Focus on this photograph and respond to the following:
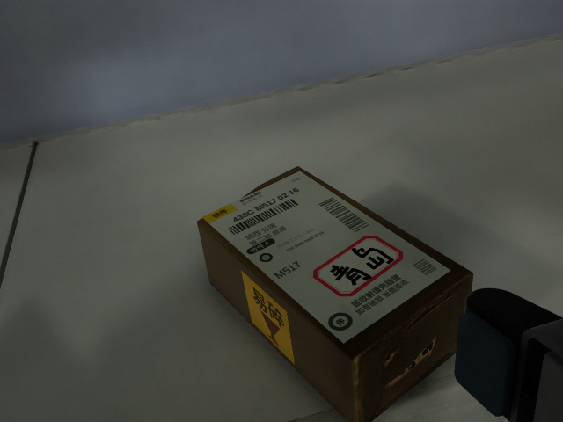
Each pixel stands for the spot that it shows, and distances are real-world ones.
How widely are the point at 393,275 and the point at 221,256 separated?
10.3 centimetres

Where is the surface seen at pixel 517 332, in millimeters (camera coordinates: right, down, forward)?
(56, 29, 134)

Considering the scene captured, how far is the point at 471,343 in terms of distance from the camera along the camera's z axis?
0.143 meters

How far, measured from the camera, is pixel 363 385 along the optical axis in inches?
10.27

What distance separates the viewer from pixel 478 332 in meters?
0.140

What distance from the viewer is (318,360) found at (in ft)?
0.919

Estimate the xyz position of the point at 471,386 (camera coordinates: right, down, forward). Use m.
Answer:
(0.049, 0.046, 0.146)

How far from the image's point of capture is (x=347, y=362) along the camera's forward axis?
25.2 cm

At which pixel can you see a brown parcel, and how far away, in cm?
(359, 328), 26.1 cm

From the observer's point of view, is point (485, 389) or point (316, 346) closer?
point (485, 389)

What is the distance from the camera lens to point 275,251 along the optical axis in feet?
1.018

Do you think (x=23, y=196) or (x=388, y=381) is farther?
(x=23, y=196)

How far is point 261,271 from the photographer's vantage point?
0.299 meters

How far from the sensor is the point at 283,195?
0.352 m

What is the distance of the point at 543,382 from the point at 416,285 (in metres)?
0.152

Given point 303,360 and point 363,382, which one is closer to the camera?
point 363,382

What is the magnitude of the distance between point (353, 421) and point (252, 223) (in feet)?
0.402
